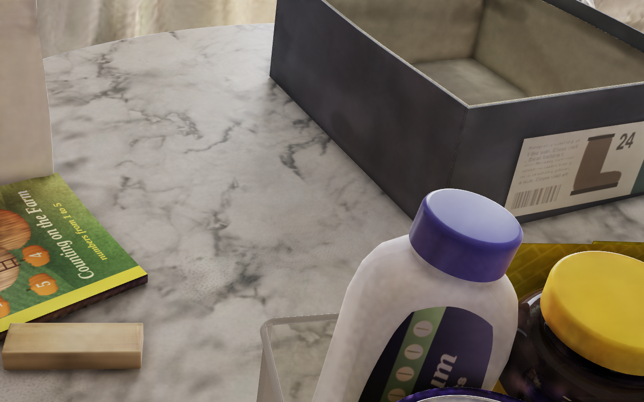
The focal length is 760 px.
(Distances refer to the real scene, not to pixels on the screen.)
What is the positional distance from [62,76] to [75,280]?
31.9 cm

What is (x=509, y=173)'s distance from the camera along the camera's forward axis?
0.57 m

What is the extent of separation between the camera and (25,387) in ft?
1.38

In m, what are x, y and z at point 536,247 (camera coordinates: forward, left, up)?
(0.320, -0.091, -0.020)

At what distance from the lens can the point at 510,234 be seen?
0.879 ft

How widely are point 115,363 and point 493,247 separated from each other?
262 millimetres

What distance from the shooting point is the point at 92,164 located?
61.4cm

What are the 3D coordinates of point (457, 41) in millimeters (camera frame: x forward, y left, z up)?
(878, -157, 185)

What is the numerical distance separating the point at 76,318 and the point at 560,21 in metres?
0.56

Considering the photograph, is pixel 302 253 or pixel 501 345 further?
pixel 302 253

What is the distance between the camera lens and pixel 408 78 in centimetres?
56.9

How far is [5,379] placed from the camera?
0.42m

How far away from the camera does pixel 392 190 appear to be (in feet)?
2.04

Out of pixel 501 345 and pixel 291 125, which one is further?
pixel 291 125

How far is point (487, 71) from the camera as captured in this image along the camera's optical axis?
87.3 centimetres

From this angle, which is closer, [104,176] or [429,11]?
[104,176]

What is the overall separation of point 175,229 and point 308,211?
0.348 ft
